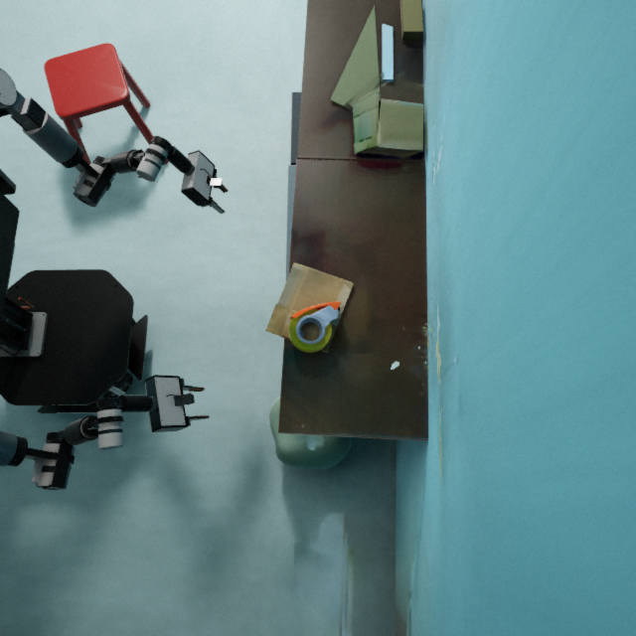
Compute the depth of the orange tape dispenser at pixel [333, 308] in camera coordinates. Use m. 1.63m
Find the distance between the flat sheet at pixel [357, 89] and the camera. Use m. 1.94m
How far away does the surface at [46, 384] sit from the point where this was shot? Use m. 2.09m
